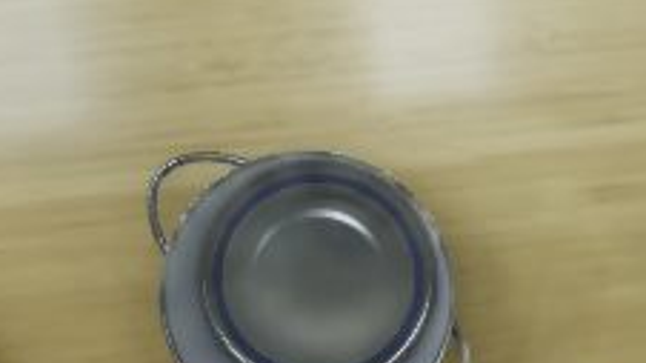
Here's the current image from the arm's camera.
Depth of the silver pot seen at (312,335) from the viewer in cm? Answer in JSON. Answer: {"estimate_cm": 33.7}
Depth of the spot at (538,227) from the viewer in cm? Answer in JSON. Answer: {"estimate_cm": 33.1}
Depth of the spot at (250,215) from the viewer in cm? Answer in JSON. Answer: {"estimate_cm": 33.9}
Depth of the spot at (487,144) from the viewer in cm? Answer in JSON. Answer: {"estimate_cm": 33.2}
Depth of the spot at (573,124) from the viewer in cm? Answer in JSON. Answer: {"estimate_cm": 32.9}
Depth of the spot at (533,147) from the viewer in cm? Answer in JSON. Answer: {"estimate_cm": 33.1}
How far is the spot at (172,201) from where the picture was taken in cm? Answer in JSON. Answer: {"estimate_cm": 34.3}
